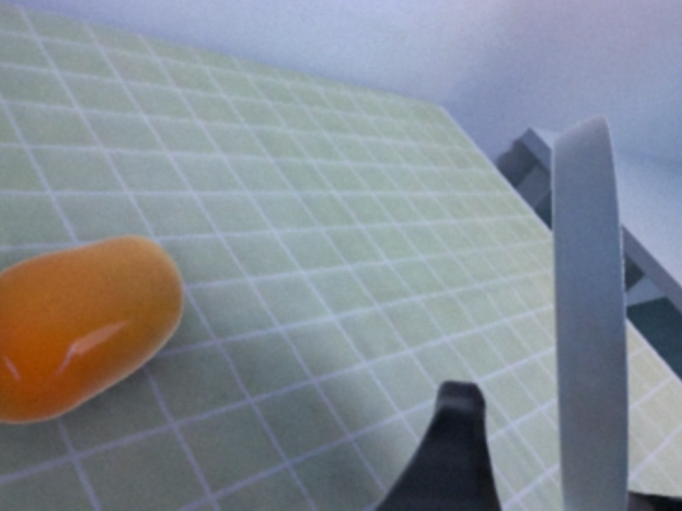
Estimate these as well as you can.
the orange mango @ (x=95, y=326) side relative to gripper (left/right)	Left
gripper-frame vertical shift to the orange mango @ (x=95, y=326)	2 in down
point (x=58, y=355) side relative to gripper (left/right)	Left
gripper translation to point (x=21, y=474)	8 in to the left, then 4 in down, then 5 in forward
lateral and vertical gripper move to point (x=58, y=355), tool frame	7 in to the left, then 2 in down
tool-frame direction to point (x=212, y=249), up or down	Down
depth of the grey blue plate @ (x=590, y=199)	9 in
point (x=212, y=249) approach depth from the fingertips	12 in
